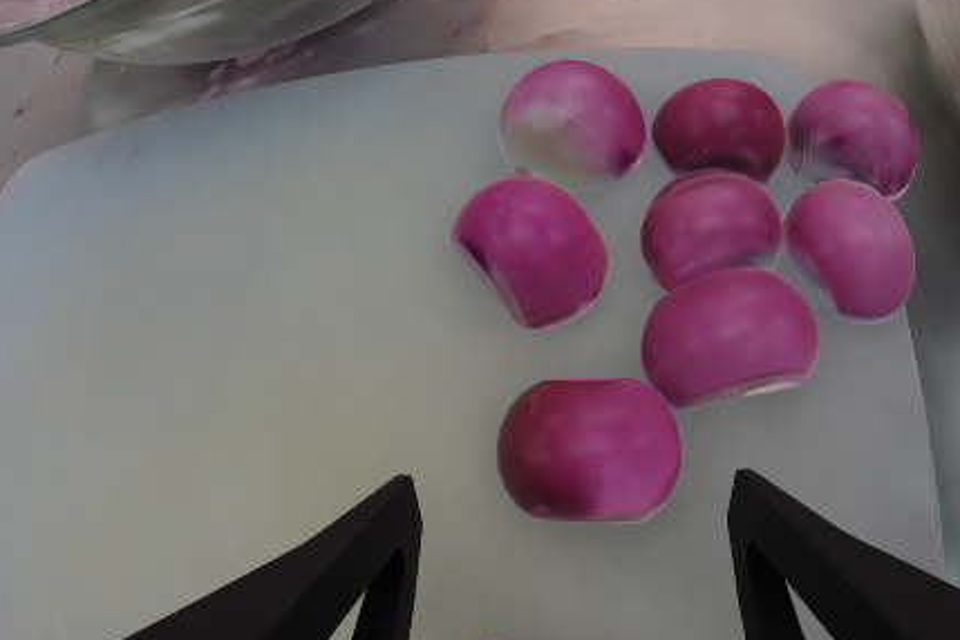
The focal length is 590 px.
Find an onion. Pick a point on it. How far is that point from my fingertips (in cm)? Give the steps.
Where the fingertips would meet: pixel (574, 498), depth ≈ 11.5 cm
Onion: pixel (625, 435), depth ≈ 14.0 cm
Ahead = object depth − fingertip depth = 14.0 − 11.5 = 2.5 cm
Right of the fingertips ≈ 1.2 cm
Down from the fingertips ≈ -0.9 cm
Straight-line distance = √(ahead² + right² + down²) = √(2.5² + 1.2² + (-0.9)²) = 2.9 cm
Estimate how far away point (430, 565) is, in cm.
15.2
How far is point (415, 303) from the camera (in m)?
0.173
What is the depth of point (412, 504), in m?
0.110
